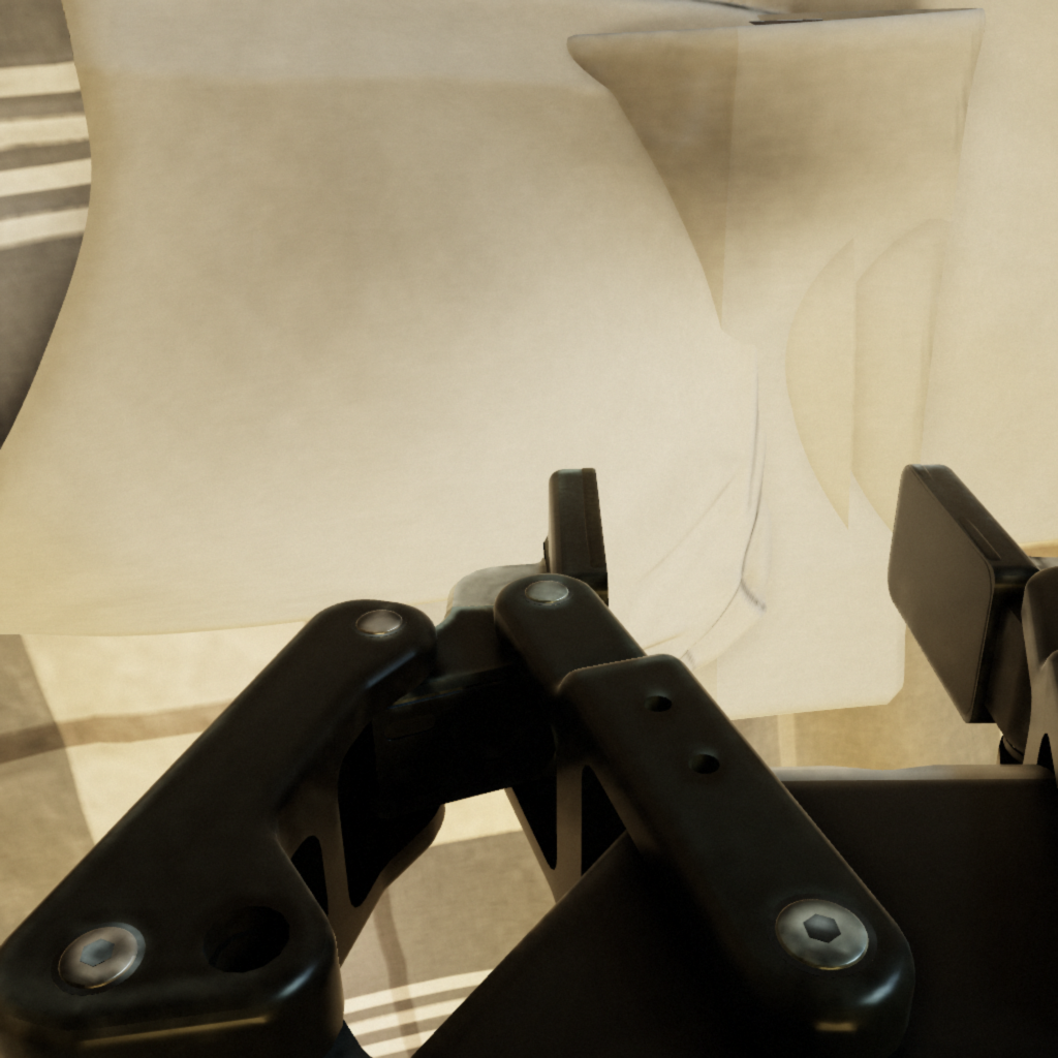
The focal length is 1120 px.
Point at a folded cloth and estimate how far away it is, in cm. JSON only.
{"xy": [846, 114], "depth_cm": 23.9}
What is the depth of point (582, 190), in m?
0.243
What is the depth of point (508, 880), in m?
0.378
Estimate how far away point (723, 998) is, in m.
0.074
